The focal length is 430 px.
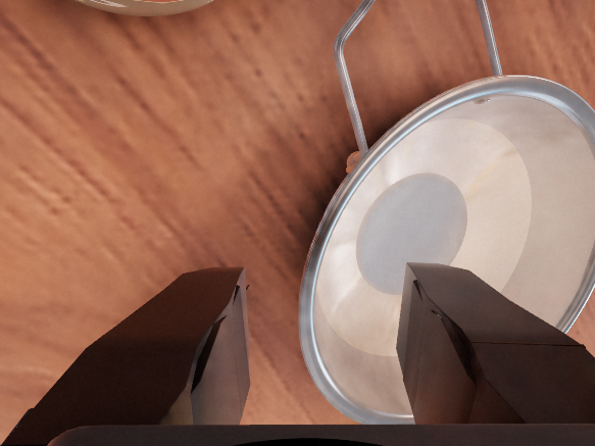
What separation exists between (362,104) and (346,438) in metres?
0.106

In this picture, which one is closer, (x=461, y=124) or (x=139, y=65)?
(x=139, y=65)

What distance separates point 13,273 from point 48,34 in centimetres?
5.3

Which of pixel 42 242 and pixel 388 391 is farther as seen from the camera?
pixel 388 391

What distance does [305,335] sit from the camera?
0.315 feet

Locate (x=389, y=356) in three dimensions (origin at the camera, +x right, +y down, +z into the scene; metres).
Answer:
(0.029, 0.042, 0.135)

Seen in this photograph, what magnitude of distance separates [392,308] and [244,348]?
7.4 cm

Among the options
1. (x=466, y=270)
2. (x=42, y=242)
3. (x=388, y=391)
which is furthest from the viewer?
(x=388, y=391)

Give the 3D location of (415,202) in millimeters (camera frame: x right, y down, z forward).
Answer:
(36, -6, 130)

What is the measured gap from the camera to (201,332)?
58mm

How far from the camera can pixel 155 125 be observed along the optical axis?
3.86 inches

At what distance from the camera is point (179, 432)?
1.6 centimetres

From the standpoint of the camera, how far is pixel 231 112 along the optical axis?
103 millimetres

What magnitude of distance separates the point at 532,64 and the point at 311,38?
0.235 feet

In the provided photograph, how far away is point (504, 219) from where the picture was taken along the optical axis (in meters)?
0.139

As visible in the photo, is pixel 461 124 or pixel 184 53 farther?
pixel 461 124

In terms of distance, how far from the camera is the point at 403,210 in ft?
0.424

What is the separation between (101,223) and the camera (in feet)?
0.333

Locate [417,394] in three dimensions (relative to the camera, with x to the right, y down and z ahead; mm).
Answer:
(21, 29, 73)

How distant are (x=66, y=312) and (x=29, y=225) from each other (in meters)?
0.024

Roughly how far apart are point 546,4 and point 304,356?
0.391 feet

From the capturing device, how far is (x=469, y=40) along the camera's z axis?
0.387 ft

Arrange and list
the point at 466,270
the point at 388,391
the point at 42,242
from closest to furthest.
the point at 466,270 < the point at 42,242 < the point at 388,391
